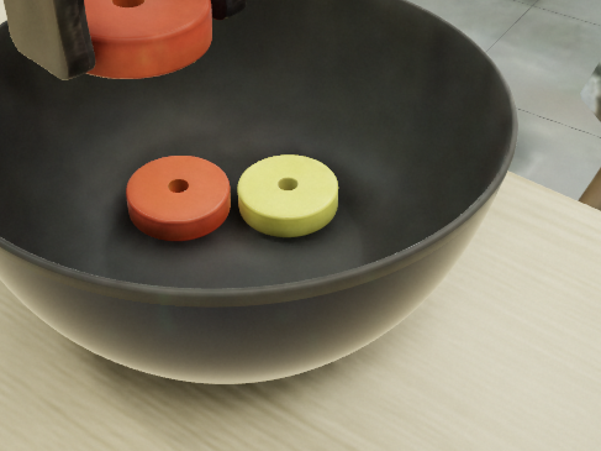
The depth of the yellow ring near 294,200 is 0.29 m.
Taking depth into account, the yellow ring near 294,200 and the spot at pixel 207,378 are 0.09 m apart.
Measured from the camera, the spot at pixel 79,379 is 0.25 m away.
Of the spot at pixel 207,378 and the spot at pixel 330,94, the more distant from the viewpoint is the spot at pixel 330,94.
The estimated depth of the spot at pixel 431,428 from the camera is 0.24 m.
